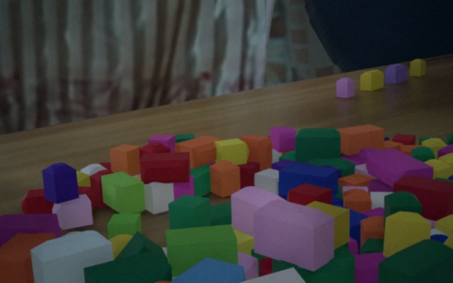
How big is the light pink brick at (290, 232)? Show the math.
Real span: about 1.8 cm
Endpoints: (253, 220), (333, 246)
Apparent span = sqrt((333 - 253)^2 + (246 - 220)^2) = 84 px
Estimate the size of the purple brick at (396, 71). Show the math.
Real span: about 1.3 cm
Endpoints: (396, 64), (396, 83)
Apparent span = 83 - 64 = 19 px
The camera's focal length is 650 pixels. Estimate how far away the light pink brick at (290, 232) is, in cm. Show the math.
Depth = focal length * real span / apparent span = 650 * 1.8 / 84 = 13.9 cm
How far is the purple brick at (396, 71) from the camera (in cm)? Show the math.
Depth = focal length * real span / apparent span = 650 * 1.3 / 19 = 44.5 cm
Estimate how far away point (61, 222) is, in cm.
20.6
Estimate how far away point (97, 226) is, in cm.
21.1
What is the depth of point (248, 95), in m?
0.424
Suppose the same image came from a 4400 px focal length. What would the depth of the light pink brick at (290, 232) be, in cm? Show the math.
Depth = focal length * real span / apparent span = 4400 * 1.8 / 84 = 94.3 cm
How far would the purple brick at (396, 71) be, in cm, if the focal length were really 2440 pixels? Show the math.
Depth = focal length * real span / apparent span = 2440 * 1.3 / 19 = 166.9 cm
